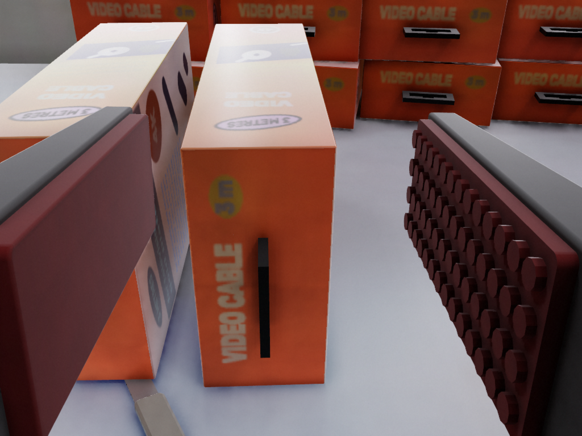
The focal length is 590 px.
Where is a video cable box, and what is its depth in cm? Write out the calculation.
Pixel: (266, 119)
Opposite edges: (185, 205), (334, 205)
Size in pixels = 334 - 185 = 149 px
Real size ~ 4.6 cm
Distance from the camera = focal length * real size / size in pixels = 590 * 4.6 / 149 = 18.2 cm
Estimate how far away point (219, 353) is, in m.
0.212
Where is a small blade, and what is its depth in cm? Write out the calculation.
Pixel: (150, 419)
Opposite edges: (138, 416), (167, 401)
Size in pixels = sqrt((167 - 138)**2 + (416 - 401)**2) = 33 px
Real size ~ 1.1 cm
Distance from the camera = focal length * real size / size in pixels = 590 * 1.1 / 33 = 19.7 cm
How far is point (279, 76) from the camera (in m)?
0.230
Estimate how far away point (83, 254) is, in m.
0.069
